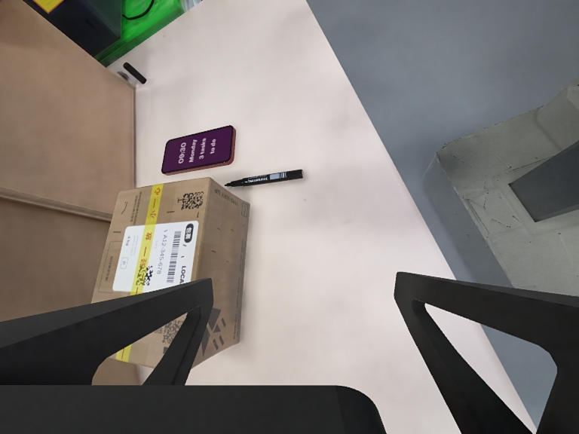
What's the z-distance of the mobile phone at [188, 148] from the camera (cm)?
40.5 cm
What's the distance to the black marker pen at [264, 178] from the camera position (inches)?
12.9 in
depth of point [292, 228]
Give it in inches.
12.2 in
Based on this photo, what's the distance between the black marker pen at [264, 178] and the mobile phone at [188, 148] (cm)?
18.4 cm
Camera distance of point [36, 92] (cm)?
33.2 cm
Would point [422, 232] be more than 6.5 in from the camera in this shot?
yes
